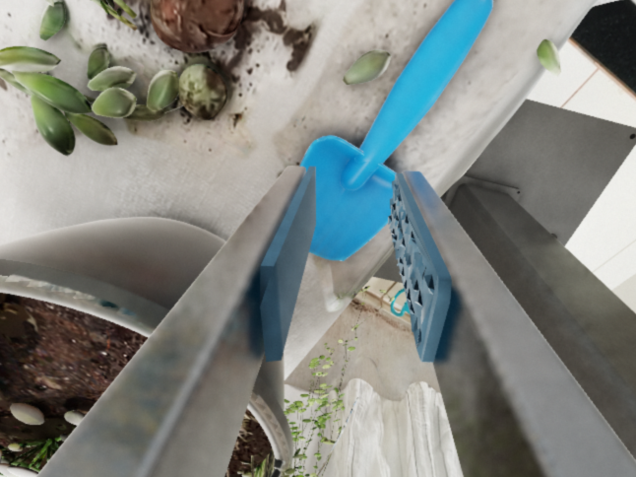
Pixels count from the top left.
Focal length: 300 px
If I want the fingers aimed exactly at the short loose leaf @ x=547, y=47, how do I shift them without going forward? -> Right by 11 centimetres, up by 5 centimetres
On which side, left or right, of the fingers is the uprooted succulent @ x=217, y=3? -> Left
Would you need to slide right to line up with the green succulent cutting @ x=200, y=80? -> No
